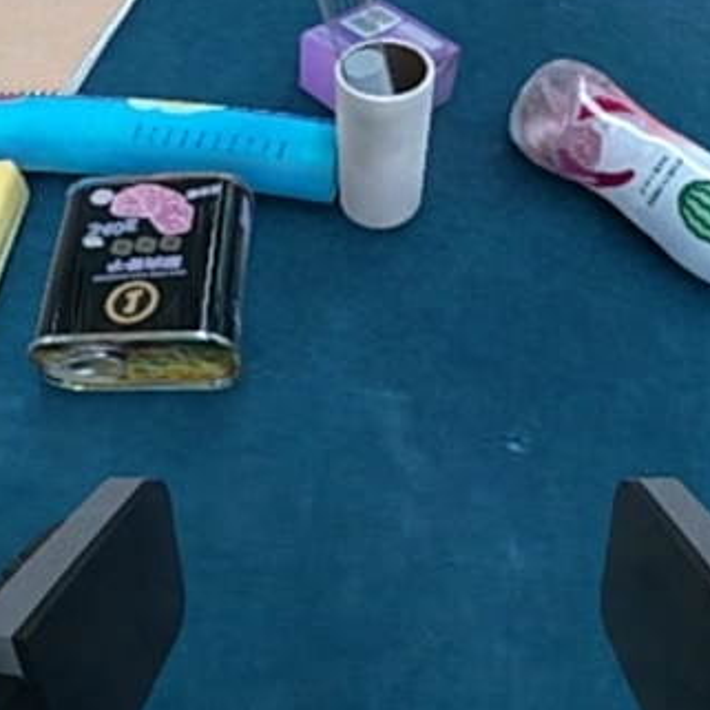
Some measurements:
Prompt: Farther one, the black tin can at [118, 328] or the point at [443, 206]?
1. the point at [443, 206]
2. the black tin can at [118, 328]
Response: 1. the point at [443, 206]

Prompt: What's the camera depth reading for the point at [456, 505]?
1. 51.1 cm
2. 30.2 cm
3. 146.0 cm
4. 86.4 cm
Response: 2. 30.2 cm

Prompt: What's the distance to the point at [611, 662] from the camera position?
1. 16.6 cm
2. 27.2 cm
3. 10.1 cm
Response: 2. 27.2 cm

Prompt: closer to camera: the point at [520, 160] or the point at [136, 164]?
1. the point at [136, 164]
2. the point at [520, 160]
Response: 1. the point at [136, 164]

Prompt: How far is the point at [133, 189] from where the picture was taken?
1. 5.8 cm
2. 10.1 cm
3. 17.8 cm
4. 31.2 cm
Response: 4. 31.2 cm

Prompt: distance camera the point at [105, 441]
1. 30.5 cm
2. 45.1 cm
Response: 1. 30.5 cm

Prompt: Measure the straight-line distance from the black tin can at [118, 328] to the point at [136, 164].
1. 79.4 cm
2. 42.2 cm
3. 12.0 cm
4. 22.5 cm
Response: 3. 12.0 cm

